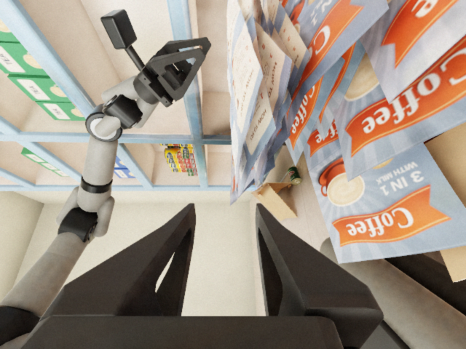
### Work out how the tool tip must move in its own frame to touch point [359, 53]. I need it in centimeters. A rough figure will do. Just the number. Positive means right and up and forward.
(+10, +8, +9)

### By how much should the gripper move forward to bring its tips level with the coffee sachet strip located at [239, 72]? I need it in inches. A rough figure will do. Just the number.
3

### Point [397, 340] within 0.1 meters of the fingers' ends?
no

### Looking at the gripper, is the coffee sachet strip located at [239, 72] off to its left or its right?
right

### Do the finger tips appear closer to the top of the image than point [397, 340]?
yes

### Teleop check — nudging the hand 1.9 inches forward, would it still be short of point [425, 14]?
no

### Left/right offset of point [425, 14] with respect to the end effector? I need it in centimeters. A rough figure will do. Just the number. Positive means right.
+10

